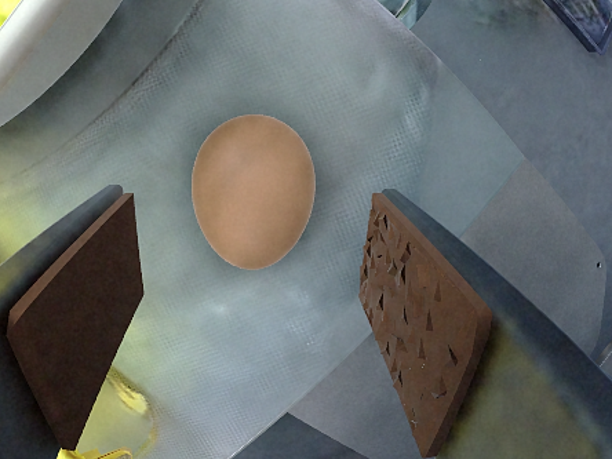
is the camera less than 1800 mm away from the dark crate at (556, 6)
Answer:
Yes
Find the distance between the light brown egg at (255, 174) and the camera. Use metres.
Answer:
0.116 m
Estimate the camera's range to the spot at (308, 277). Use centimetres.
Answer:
16.5 cm
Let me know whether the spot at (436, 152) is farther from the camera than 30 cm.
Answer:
No
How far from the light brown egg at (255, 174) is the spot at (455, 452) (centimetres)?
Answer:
9.0 cm
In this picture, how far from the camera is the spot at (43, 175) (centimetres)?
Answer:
14.8 cm
